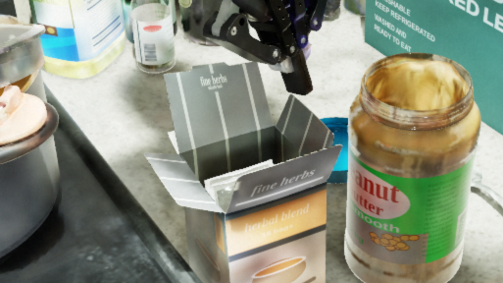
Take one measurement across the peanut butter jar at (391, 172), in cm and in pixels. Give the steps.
Physical size ≈ 9.8 cm
Edges: (348, 171), (472, 175)
Size in pixels = sqrt((472 - 348)^2 + (175 - 171)^2) = 124 px
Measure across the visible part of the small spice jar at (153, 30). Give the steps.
Physical size ≈ 4.6 cm
Edges: (133, 33), (173, 29)
Size in pixels = sqrt((173 - 133)^2 + (33 - 29)^2) = 40 px
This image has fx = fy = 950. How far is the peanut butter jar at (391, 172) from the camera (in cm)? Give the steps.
Distance = focal length * physical size / size in pixels = 950 * 9.8 / 124 = 75.1 cm
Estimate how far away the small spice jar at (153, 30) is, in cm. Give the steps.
Distance = focal length * physical size / size in pixels = 950 * 4.6 / 40 = 109.2 cm
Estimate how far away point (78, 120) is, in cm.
103.5
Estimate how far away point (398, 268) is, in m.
0.78
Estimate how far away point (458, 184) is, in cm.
74.2
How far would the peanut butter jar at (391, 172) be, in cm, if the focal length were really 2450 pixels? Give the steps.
Distance = focal length * physical size / size in pixels = 2450 * 9.8 / 124 = 193.6 cm
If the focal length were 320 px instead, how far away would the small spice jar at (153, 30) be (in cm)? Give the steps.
Distance = focal length * physical size / size in pixels = 320 * 4.6 / 40 = 36.8 cm
